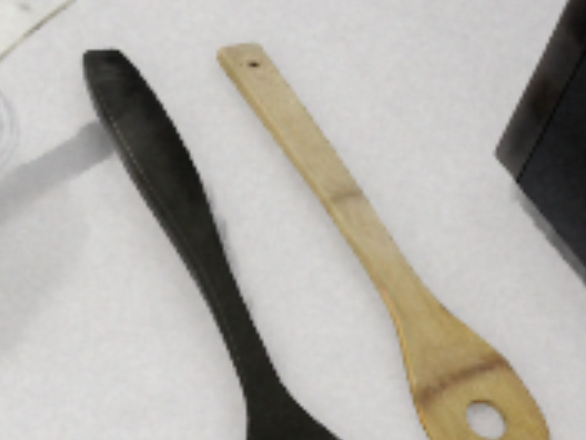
spatial distance the light wooden utensil at <431, 361> to point <534, 318> ... 0.075 m.
farthest of point <158, 58> and point <464, 371> ... Point <158, 58>.
point <547, 28> ↔ point <577, 238> distance ... 0.225 m.
the light wooden utensil at <431, 361> distance to camera ... 0.542 m.
